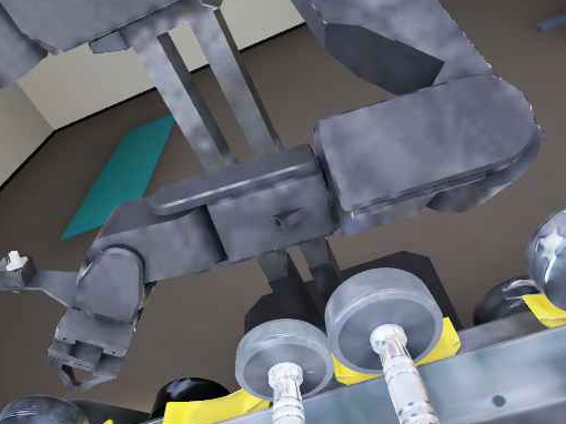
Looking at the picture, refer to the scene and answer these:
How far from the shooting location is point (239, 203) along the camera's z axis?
0.358m

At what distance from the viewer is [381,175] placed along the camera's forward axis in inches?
12.89

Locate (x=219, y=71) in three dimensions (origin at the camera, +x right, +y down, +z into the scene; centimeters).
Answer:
(-10.0, -22.0, 67.2)

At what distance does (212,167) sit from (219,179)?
40.4 cm

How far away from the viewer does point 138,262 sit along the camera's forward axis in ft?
1.215

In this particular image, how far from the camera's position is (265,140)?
0.743 metres

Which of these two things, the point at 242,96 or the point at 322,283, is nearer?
the point at 242,96

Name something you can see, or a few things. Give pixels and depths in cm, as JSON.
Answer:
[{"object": "small dumbbell", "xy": [290, 360], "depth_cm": 46.7}]

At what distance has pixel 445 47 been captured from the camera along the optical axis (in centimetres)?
37.1

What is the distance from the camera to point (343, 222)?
35.2 cm

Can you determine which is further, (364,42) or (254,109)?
(254,109)

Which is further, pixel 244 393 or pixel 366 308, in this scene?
pixel 244 393

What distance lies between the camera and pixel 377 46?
0.398m

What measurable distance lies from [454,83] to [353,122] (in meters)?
0.087

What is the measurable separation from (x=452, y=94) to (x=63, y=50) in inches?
17.88

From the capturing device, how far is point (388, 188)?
12.78 inches

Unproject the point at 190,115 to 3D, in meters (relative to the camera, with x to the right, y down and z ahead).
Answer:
(-0.153, -0.159, 0.712)

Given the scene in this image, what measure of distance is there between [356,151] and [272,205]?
0.084 metres
